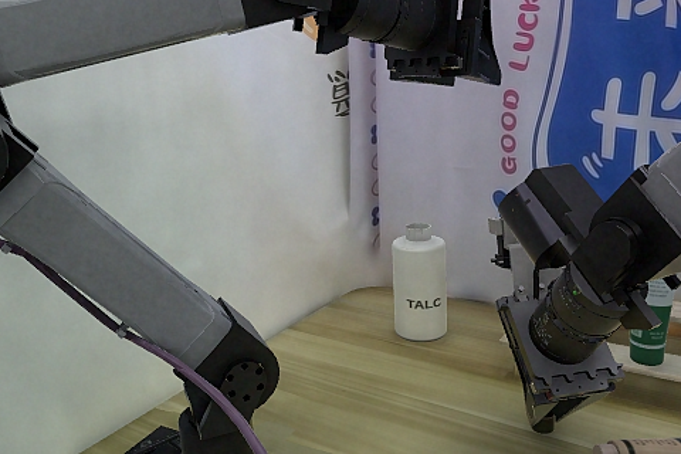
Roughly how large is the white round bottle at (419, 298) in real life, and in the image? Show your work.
Real span ≈ 15.5 cm
Opposite edges: (417, 222), (421, 341)
Apparent span = √((421 - 417)² + (341 - 222)²) = 119 px
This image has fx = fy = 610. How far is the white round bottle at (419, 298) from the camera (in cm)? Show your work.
Distance = focal length × real span / apparent span = 610 × 15.5 / 119 = 79.5 cm
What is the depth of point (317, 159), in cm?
90.6
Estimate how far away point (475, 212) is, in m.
0.90
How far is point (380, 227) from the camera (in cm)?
99.0
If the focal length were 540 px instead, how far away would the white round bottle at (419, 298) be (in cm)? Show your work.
Distance = focal length × real span / apparent span = 540 × 15.5 / 119 = 70.3 cm
